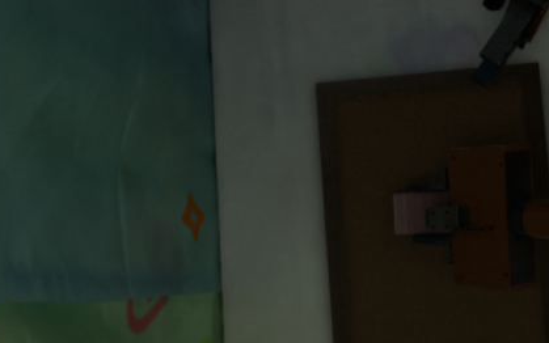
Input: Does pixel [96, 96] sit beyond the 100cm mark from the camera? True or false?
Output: False
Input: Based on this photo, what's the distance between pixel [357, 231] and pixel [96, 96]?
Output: 46.1cm
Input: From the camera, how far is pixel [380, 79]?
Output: 103.8cm
